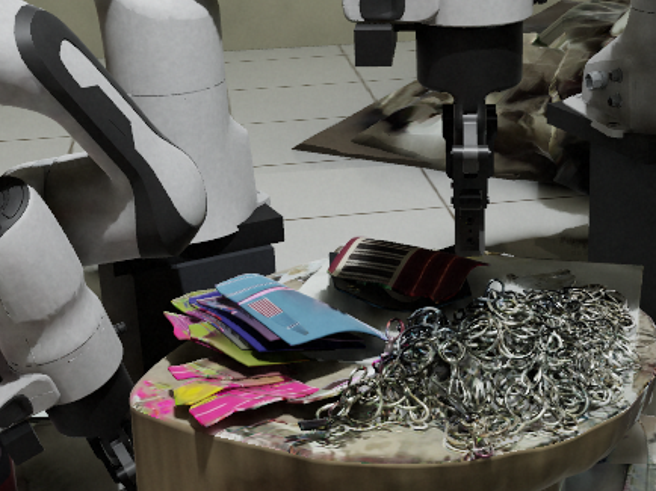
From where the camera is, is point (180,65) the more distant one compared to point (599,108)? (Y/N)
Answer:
N.
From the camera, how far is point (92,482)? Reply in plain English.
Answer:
It's 1.26 m away.
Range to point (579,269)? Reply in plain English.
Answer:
Around 1.15 m.
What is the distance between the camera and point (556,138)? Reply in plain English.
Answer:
Looks like 2.09 m.
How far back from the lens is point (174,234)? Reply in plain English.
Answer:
Approximately 1.06 m.
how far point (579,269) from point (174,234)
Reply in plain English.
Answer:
Approximately 0.36 m.
